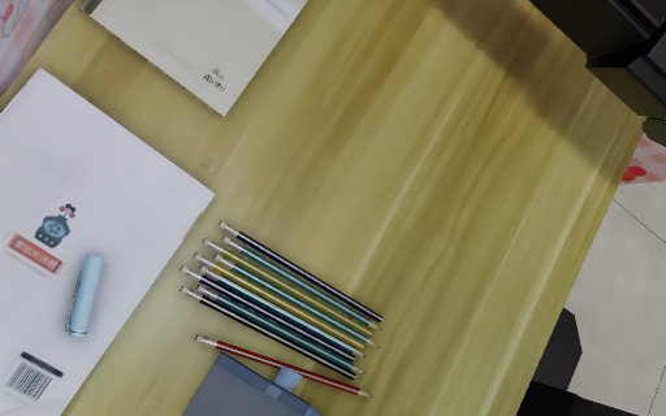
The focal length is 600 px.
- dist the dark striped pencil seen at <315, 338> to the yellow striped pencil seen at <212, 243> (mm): 133
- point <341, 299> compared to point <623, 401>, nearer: point <341, 299>
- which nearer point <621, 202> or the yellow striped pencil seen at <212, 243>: yellow striped pencil seen at <212, 243>
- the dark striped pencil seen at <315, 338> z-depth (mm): 570
